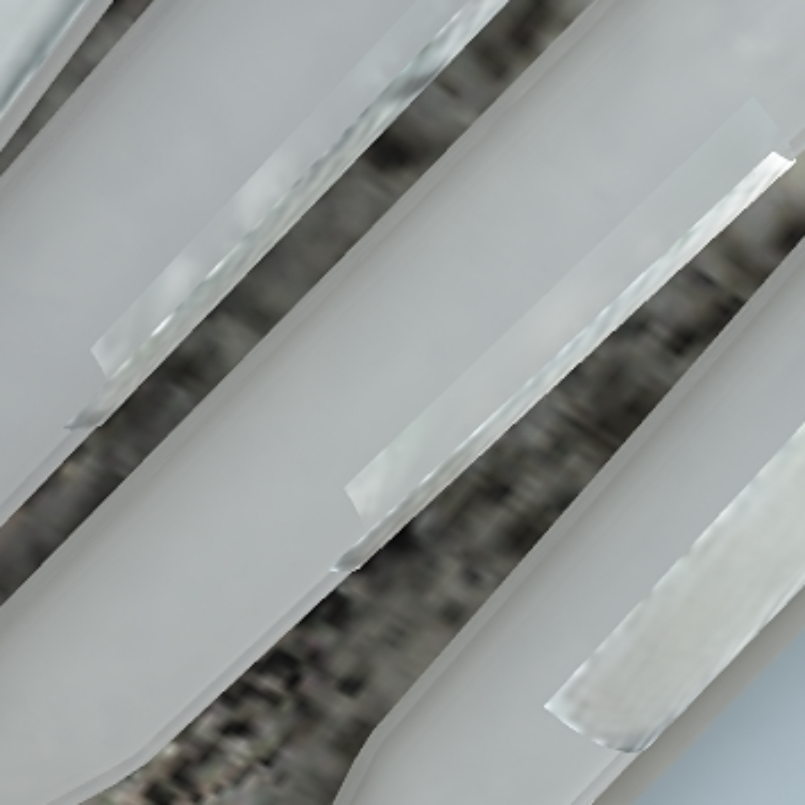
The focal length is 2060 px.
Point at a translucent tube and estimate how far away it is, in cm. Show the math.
Position in the image: (286, 37)
Endpoints: (120, 39), (303, 215)
Span in pixels = sqrt((303 - 120)**2 + (215 - 39)**2) = 254 px
Real span ~ 1.5 cm
Distance = focal length * real span / span in pixels = 2060 * 1.5 / 254 = 12.2 cm
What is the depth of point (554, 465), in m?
0.151
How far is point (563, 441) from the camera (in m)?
0.150
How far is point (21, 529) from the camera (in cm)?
15.0
